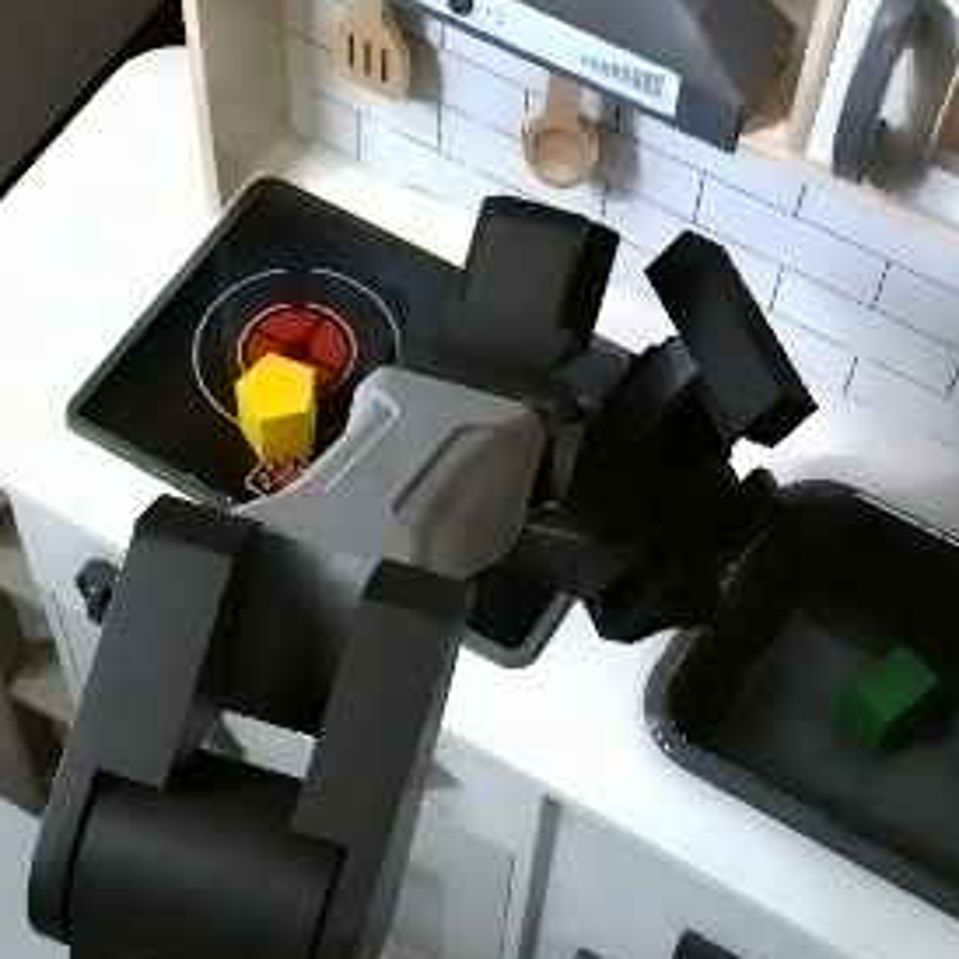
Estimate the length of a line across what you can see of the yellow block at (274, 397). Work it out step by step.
True size ~ 5.3 cm
Endpoints: (274, 354), (274, 461)
Apparent size = 461 - 354 = 107 px
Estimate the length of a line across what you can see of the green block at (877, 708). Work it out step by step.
True size ~ 4.9 cm
Endpoints: (852, 734), (921, 665)
Apparent size = sqrt((921 - 852)**2 + (734 - 665)**2) = 98 px
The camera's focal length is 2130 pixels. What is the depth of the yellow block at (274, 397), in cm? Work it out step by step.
Distance from the camera = focal length * true size / apparent size = 2130 * 5.3 / 107 = 105.5 cm
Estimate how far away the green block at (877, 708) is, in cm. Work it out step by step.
Distance from the camera = focal length * true size / apparent size = 2130 * 4.9 / 98 = 106.5 cm
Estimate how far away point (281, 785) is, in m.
0.57
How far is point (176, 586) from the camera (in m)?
0.56
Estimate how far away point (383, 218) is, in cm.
114.9
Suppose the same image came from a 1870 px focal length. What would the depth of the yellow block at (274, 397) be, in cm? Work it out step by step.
Distance from the camera = focal length * true size / apparent size = 1870 * 5.3 / 107 = 92.6 cm
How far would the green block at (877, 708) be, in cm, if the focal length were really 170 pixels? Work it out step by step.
Distance from the camera = focal length * true size / apparent size = 170 * 4.9 / 98 = 8.5 cm
